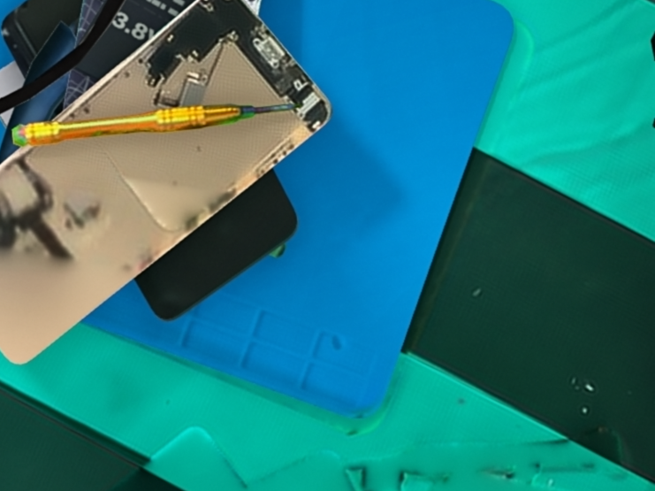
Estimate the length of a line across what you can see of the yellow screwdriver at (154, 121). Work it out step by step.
True size ≈ 12.1 cm
Opposite edges: (12, 137), (301, 106)
Size in pixels = √((301 − 12)² + (137 − 106)²) = 291 px
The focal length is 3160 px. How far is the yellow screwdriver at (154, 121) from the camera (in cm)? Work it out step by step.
Depth = focal length × true size ÷ size in pixels = 3160 × 12.1 ÷ 291 = 131.4 cm
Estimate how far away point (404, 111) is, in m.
1.379
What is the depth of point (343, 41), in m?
1.383
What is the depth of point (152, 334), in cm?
135.8
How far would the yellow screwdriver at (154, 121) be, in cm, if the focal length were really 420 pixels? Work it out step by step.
Depth = focal length × true size ÷ size in pixels = 420 × 12.1 ÷ 291 = 17.5 cm
